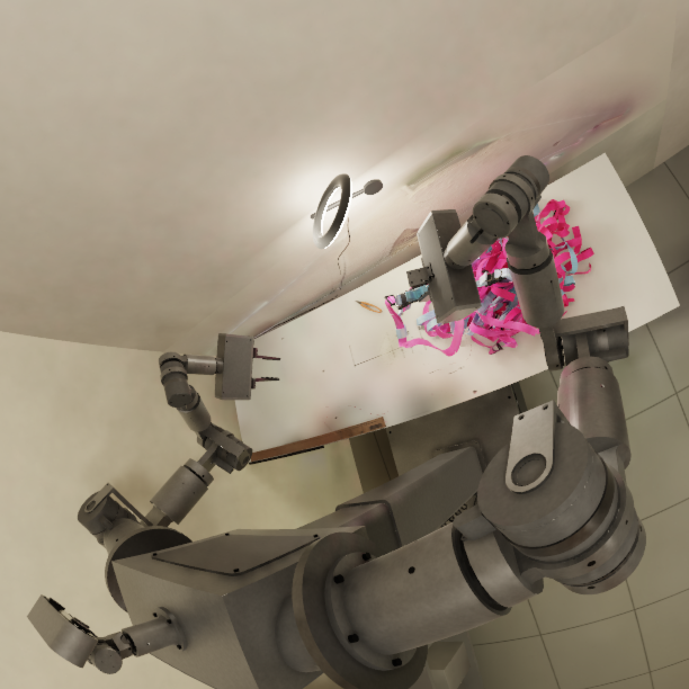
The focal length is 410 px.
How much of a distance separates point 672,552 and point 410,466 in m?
1.265

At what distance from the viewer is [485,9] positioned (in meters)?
0.485

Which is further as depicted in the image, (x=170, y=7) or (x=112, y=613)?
(x=112, y=613)

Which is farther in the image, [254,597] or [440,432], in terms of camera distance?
[440,432]

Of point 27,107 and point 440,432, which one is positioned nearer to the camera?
point 27,107

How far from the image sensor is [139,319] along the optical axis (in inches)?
44.31

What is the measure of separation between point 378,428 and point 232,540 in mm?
642

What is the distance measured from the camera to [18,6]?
0.855 feet

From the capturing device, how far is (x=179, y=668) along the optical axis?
1.463 feet

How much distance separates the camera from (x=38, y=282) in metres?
0.791

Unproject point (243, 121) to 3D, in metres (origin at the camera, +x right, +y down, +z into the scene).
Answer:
(-0.179, -0.371, 0.602)

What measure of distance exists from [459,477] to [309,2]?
1.225m

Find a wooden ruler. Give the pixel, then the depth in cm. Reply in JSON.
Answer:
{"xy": [268, 453], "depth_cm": 146.8}

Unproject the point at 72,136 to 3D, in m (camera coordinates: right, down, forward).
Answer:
(-0.451, -0.306, 0.494)

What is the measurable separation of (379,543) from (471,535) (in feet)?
1.646

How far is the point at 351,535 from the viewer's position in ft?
1.601

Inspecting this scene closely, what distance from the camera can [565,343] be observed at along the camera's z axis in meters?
0.609

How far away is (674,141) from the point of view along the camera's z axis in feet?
3.658
